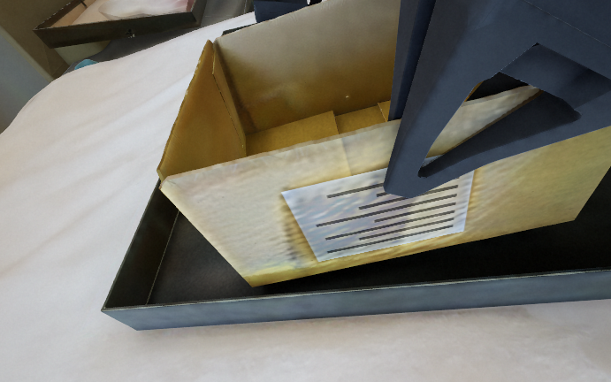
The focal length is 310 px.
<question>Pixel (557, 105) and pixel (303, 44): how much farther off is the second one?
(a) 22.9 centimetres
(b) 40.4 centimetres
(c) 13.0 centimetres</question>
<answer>c</answer>
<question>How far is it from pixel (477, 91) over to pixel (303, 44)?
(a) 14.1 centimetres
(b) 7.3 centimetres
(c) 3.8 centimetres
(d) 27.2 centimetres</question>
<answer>a</answer>
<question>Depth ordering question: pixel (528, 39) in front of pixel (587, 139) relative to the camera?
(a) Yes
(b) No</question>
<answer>a</answer>
